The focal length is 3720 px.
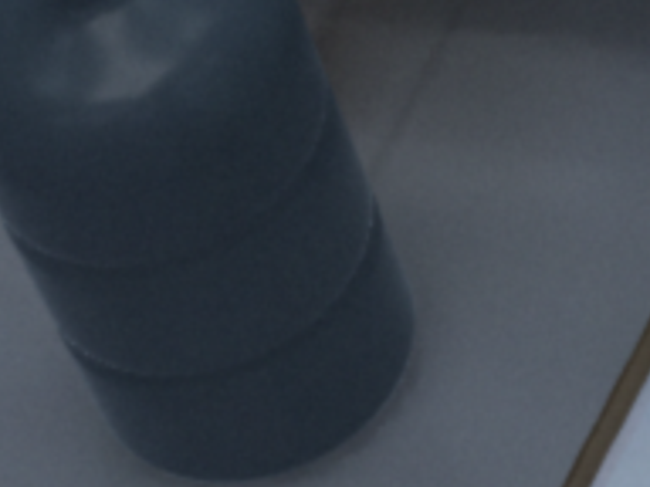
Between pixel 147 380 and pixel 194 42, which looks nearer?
pixel 194 42

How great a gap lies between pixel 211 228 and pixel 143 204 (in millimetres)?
60

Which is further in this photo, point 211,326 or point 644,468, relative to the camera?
point 211,326

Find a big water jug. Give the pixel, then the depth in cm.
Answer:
(214, 167), 267.2 cm

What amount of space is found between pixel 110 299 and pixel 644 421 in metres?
0.612

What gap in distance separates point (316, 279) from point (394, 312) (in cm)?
13.0

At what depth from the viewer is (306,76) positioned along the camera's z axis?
2.731m

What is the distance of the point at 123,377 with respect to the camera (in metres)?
2.851

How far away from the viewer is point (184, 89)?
264.6 cm

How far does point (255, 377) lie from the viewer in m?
2.824

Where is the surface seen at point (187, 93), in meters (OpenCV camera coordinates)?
(-0.097, -0.107, 2.647)

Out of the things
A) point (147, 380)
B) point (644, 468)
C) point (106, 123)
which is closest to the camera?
point (644, 468)

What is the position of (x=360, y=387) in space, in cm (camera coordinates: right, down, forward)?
(2.8, 11.2, 288.9)

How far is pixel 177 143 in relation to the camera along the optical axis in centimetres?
264.9

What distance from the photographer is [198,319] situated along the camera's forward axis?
276.8 centimetres

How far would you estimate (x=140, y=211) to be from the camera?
8.791 ft

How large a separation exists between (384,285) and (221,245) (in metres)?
0.202

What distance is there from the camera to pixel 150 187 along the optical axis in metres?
2.663
